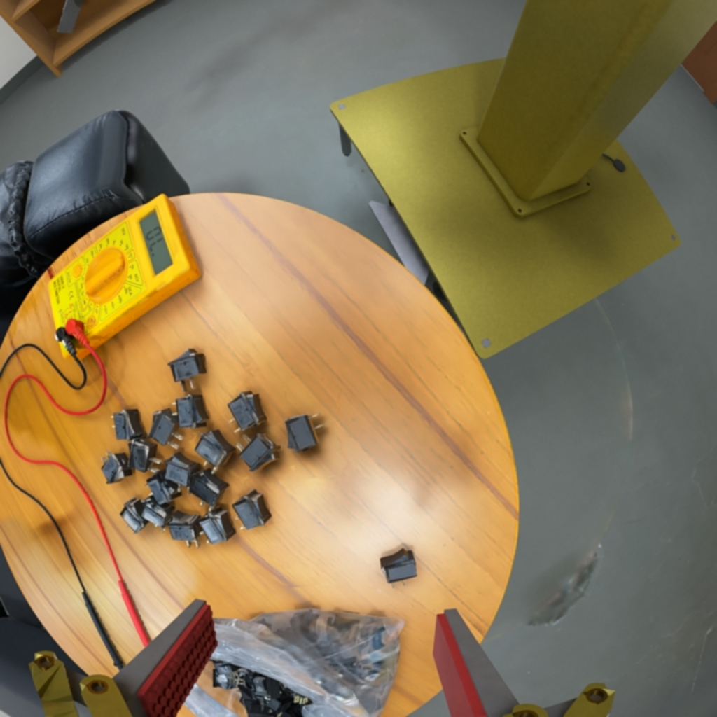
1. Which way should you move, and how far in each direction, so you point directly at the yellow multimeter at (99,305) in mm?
left 164, up 149
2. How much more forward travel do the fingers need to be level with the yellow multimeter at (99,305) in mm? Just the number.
72
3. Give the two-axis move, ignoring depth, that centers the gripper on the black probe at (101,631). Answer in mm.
left 207, down 120
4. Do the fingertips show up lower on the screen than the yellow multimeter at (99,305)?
yes
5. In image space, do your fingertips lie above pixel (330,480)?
no
